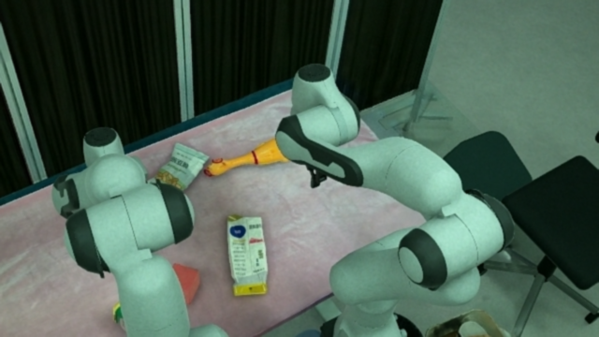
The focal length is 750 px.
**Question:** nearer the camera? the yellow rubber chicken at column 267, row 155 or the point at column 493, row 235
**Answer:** Checking the yellow rubber chicken at column 267, row 155 against the point at column 493, row 235, the one with less depth is the point at column 493, row 235.

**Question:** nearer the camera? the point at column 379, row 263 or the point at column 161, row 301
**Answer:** Checking the point at column 379, row 263 against the point at column 161, row 301, the one with less depth is the point at column 161, row 301.

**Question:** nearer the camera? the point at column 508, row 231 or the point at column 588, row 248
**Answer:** Checking the point at column 508, row 231 against the point at column 588, row 248, the one with less depth is the point at column 508, row 231.

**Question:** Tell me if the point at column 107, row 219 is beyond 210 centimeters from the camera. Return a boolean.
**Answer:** false

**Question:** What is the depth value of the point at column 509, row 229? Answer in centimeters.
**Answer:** The distance between the lens and the point at column 509, row 229 is 130 centimeters.

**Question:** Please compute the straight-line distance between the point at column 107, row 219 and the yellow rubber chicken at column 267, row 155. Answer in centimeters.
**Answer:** distance from the point at column 107, row 219 to the yellow rubber chicken at column 267, row 155 is roughly 96 centimeters

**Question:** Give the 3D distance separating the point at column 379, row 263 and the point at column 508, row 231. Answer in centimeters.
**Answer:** Straight-line distance, the point at column 379, row 263 to the point at column 508, row 231: 30 centimeters.

